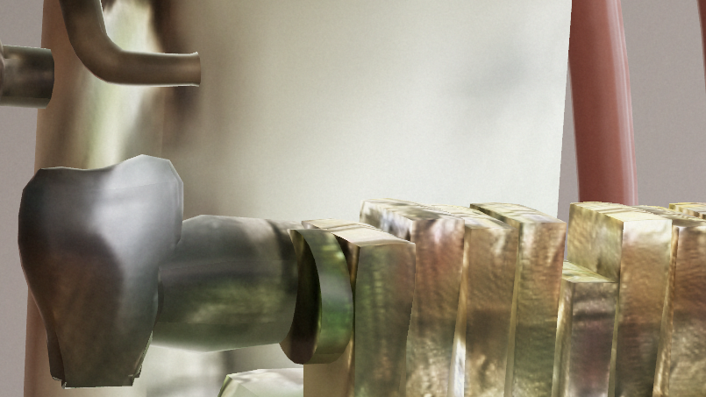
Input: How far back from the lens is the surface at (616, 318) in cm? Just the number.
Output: 53.8
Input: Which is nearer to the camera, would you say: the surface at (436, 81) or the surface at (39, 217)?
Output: surface at (39, 217)
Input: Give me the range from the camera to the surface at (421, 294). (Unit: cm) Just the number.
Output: 51.8
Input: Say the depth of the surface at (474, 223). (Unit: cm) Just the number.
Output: 52.3
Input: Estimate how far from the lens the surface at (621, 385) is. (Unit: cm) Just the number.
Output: 54.1
